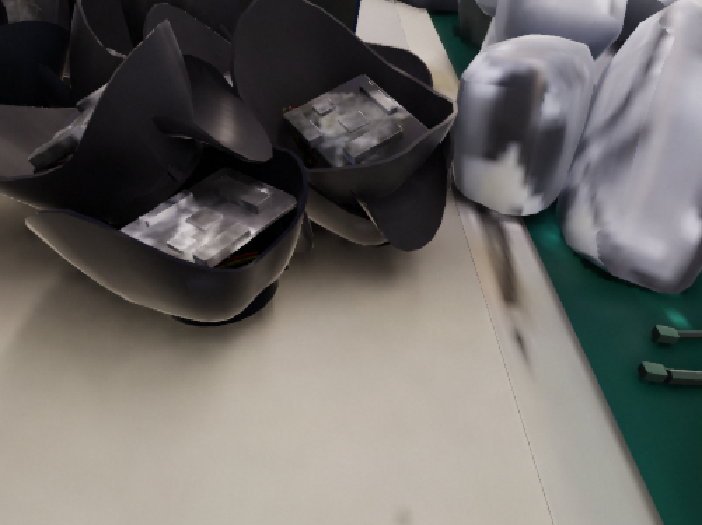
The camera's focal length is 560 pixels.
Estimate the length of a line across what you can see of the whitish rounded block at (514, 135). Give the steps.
Physical size ≈ 11.4 cm
Endpoints: (497, 211), (537, 35)
Size in pixels = √((537 − 497)² + (211 − 35)²) = 180 px
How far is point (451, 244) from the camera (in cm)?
30.0
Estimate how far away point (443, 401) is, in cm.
21.3
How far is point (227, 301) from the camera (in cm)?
18.6
